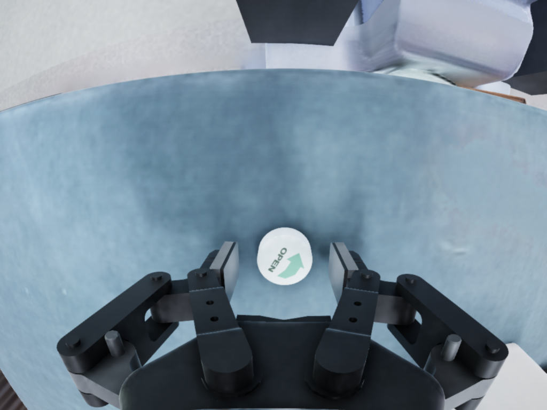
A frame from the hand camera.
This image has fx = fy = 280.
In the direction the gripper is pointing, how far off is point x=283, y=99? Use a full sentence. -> Only counting the approach direction, point x=283, y=99 is forward of the fingertip plane by 18 mm.
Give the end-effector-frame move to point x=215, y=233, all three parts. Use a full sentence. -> The three-part move needed to put the fingertips on point x=215, y=233 is 42 mm left, 9 mm up and 18 mm forward.
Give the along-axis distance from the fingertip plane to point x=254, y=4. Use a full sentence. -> Only counting the approach direction, point x=254, y=4 is forward of the fingertip plane by 186 mm.
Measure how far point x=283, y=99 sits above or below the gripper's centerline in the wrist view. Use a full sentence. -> In the tool frame, the up-or-down offset from the tool line to point x=283, y=99 is 88 mm up.
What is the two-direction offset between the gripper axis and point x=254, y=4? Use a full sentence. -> Aligning the claw with point x=254, y=4 in the gripper's own frame takes 35 mm left and 234 mm up.
